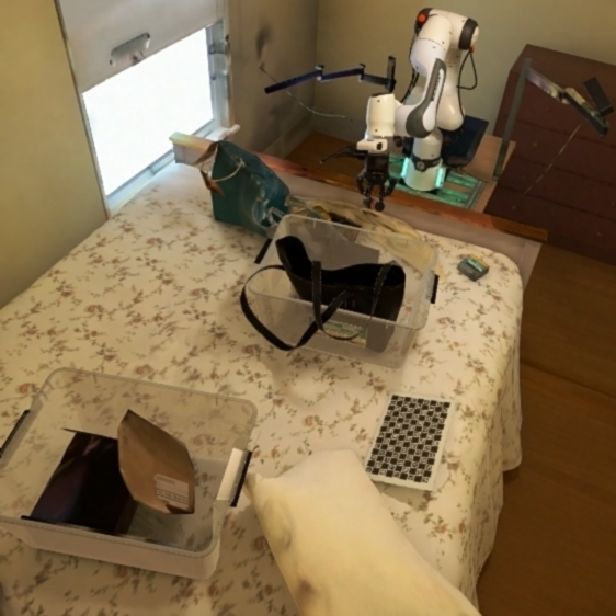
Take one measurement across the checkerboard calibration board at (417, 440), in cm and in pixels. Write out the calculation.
True size ≈ 20.1 cm
Opposite edges: (377, 430), (443, 448)
Apparent size = √((443 − 377)² + (448 − 430)²) = 68 px
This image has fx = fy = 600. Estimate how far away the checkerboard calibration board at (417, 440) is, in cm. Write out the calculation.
Depth = focal length × true size ÷ apparent size = 600 × 20.1 ÷ 68 = 177.4 cm
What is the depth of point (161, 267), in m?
2.18
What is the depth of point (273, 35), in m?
3.48
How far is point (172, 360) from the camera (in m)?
1.90
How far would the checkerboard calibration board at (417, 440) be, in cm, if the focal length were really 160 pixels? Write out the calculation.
Depth = focal length × true size ÷ apparent size = 160 × 20.1 ÷ 68 = 47.3 cm
